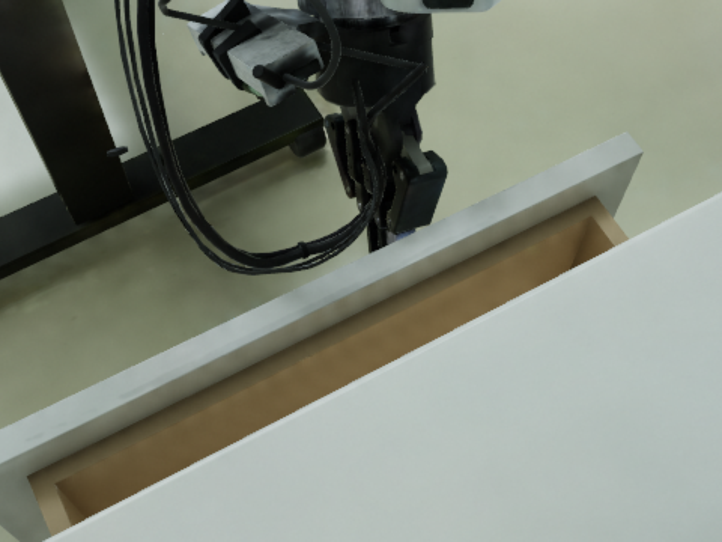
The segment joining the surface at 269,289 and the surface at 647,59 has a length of 67 centimetres.
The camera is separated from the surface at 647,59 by 150 centimetres.
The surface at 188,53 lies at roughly 149 centimetres from the camera.
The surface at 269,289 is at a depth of 131 centimetres.
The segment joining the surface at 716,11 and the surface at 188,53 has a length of 81 centimetres.
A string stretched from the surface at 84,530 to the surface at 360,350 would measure 33 centimetres.
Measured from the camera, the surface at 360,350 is 65 centimetres away.
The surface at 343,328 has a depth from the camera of 62 centimetres.
